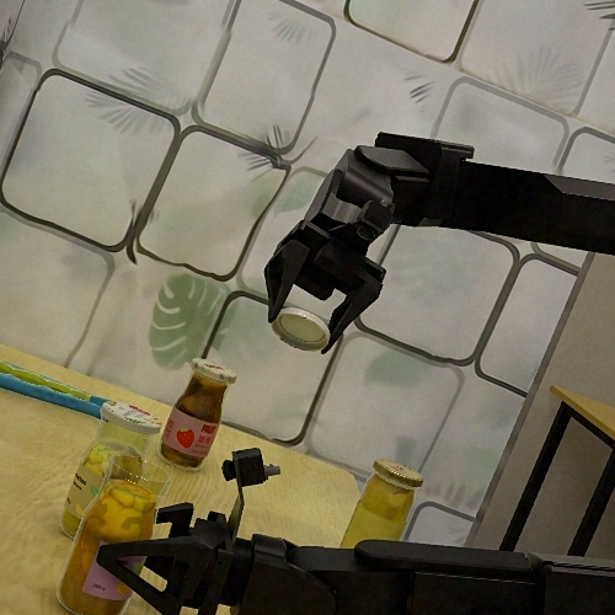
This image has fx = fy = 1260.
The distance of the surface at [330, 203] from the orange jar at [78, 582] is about 1.5 feet.
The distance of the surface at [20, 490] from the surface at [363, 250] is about 1.4 feet.
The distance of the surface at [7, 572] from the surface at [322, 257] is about 1.4 feet.
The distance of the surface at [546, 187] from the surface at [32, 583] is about 2.6 feet.
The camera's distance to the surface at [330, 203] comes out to 4.2 feet.
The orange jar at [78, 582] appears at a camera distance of 3.3 feet.
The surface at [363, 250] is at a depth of 4.1 feet.
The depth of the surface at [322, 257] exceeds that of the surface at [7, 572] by 0.6 feet.
